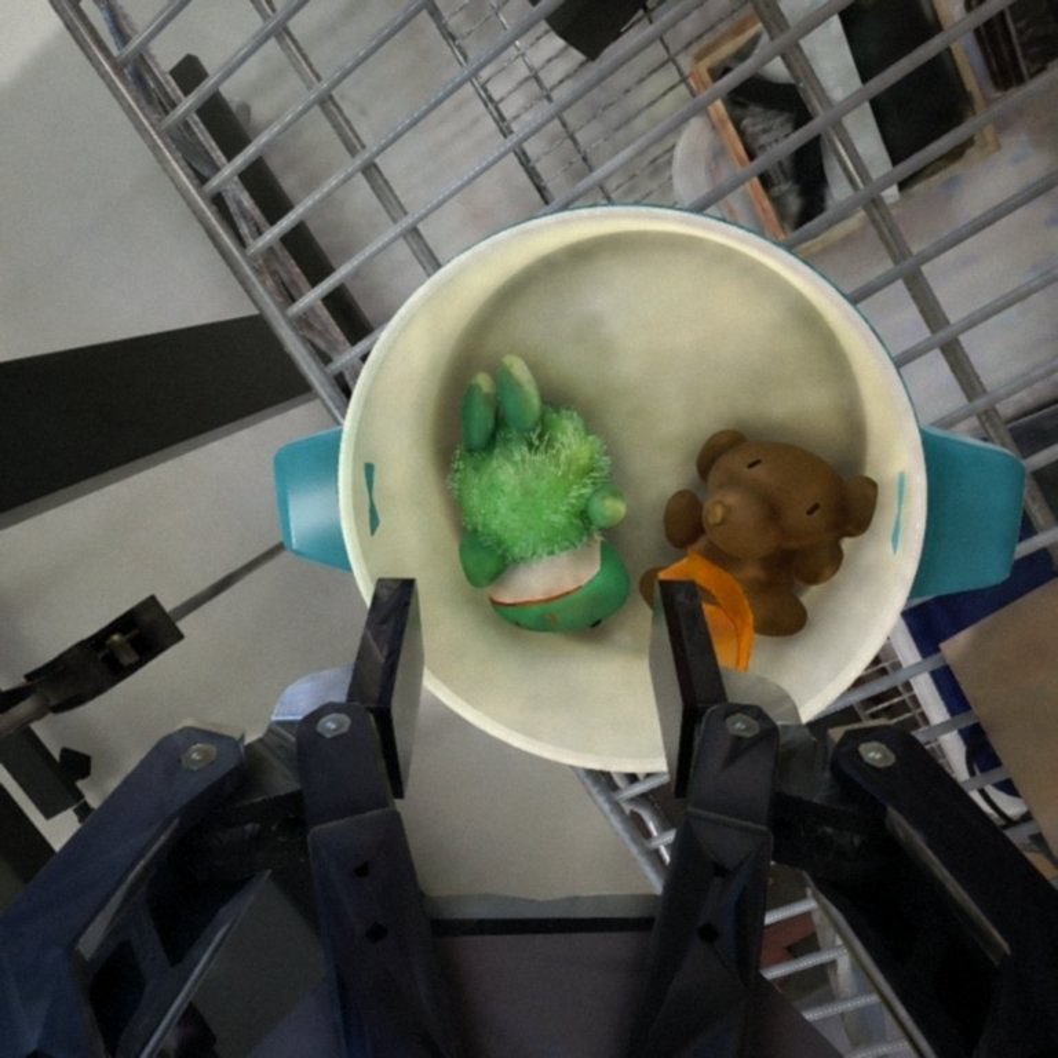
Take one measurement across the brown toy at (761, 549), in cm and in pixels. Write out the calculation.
Real size ≈ 4.3 cm
Edges: (675, 493), (816, 585)
Size in pixels = √((816 − 675)² + (585 − 493)²) = 168 px
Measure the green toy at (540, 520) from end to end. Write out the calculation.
Real size ≈ 7.2 cm
Edges: (515, 355), (558, 632)
Size in pixels = √((558 − 515)² + (632 − 355)²) = 280 px
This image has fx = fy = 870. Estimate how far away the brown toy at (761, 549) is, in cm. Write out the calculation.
Depth = focal length × real size ÷ size in pixels = 870 × 4.3 ÷ 168 = 22.3 cm
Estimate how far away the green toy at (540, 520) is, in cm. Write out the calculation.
Depth = focal length × real size ÷ size in pixels = 870 × 7.2 ÷ 280 = 22.4 cm
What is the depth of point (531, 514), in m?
0.22
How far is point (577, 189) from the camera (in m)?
0.22
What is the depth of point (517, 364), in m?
0.21
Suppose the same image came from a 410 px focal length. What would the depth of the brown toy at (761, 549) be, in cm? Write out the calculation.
Depth = focal length × real size ÷ size in pixels = 410 × 4.3 ÷ 168 = 10.5 cm
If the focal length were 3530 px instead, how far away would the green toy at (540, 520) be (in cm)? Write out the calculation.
Depth = focal length × real size ÷ size in pixels = 3530 × 7.2 ÷ 280 = 90.8 cm
